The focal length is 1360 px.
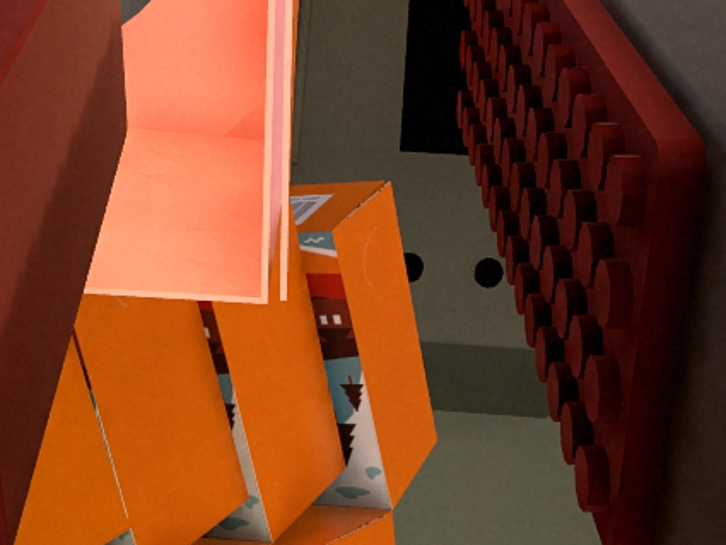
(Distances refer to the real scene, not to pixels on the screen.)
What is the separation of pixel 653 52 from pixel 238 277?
0.066 meters

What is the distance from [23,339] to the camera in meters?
0.068

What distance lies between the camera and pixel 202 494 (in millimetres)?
359

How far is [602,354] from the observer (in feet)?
0.218

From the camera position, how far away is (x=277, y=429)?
381mm

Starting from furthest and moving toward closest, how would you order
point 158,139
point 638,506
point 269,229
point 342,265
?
point 342,265 > point 158,139 > point 269,229 > point 638,506

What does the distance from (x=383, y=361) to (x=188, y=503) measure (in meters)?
0.086

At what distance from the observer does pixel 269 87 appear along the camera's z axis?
114 mm

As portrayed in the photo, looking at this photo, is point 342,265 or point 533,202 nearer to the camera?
point 533,202

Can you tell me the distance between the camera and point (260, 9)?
0.156m

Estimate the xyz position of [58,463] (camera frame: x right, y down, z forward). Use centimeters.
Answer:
(-7.2, 4.5, 32.1)

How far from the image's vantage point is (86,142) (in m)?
0.090

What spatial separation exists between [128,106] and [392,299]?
26.7 centimetres

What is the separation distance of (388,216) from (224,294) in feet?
0.990

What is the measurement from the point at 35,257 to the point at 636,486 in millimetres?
32

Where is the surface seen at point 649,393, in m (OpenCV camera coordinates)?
(0.013, 0.005, 0.062)

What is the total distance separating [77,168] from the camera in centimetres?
8.6

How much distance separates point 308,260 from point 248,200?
24.9cm

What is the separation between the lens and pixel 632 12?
2.76 inches

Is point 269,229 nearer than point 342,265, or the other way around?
point 269,229

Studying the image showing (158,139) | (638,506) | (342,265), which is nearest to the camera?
(638,506)

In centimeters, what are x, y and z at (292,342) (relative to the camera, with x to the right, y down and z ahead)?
(-2.0, 2.0, 38.9)

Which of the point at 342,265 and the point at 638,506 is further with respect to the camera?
the point at 342,265
